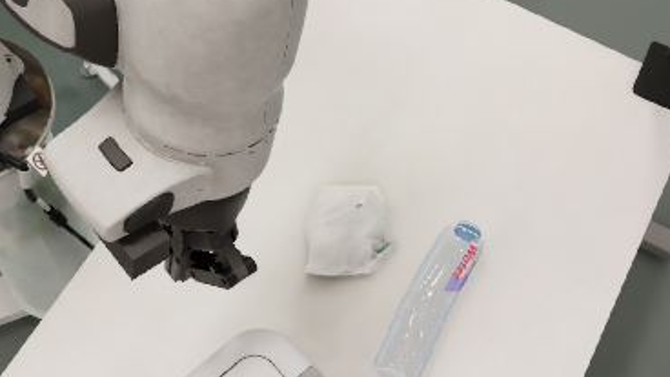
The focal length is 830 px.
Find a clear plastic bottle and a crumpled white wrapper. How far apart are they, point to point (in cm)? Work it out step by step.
Clear plastic bottle: at (403, 372), depth ≈ 92.4 cm
Crumpled white wrapper: at (350, 228), depth ≈ 101.8 cm
Difference across the image ≈ 16.6 cm
Depth difference = 101.8 − 92.4 = 9.4 cm
Total distance = √(difference across the image² + depth difference²) = √(16.6² + 9.4²) = 19.1 cm
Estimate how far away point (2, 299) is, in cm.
166.1
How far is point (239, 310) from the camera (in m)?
1.001
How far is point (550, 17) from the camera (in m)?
2.139
